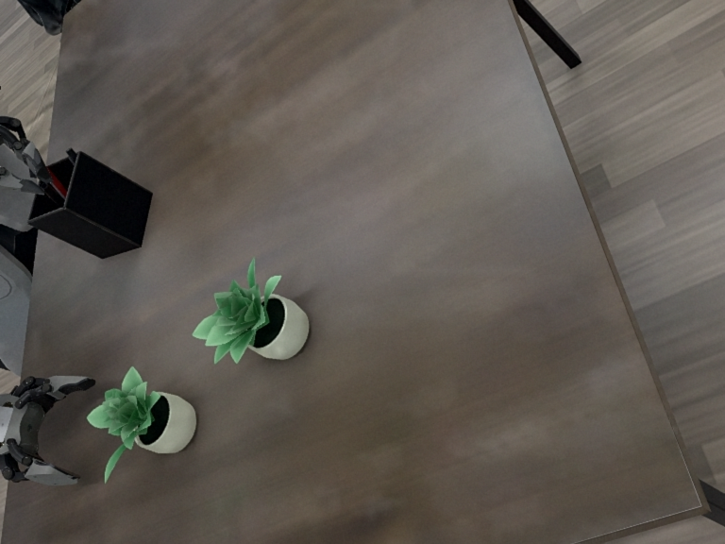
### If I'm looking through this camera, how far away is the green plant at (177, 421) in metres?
0.788 m

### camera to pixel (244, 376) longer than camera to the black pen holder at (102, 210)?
no

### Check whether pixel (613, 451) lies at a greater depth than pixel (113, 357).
no

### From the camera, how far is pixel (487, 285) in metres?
0.663 m

